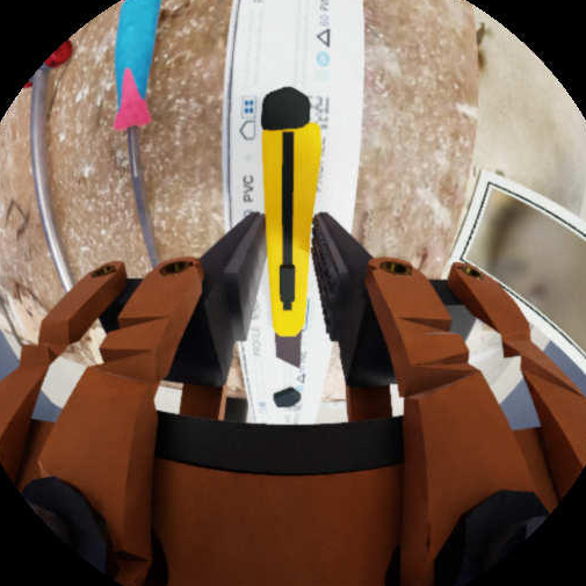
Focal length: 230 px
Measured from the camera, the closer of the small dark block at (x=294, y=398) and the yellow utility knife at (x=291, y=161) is the yellow utility knife.
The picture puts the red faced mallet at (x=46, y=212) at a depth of 12.9 cm.
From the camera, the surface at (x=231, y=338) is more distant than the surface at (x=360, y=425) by 3.6 cm.
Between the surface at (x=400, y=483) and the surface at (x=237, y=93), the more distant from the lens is the surface at (x=237, y=93).
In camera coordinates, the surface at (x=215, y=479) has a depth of 1.4 cm.
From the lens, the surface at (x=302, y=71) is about 8.4 cm away.
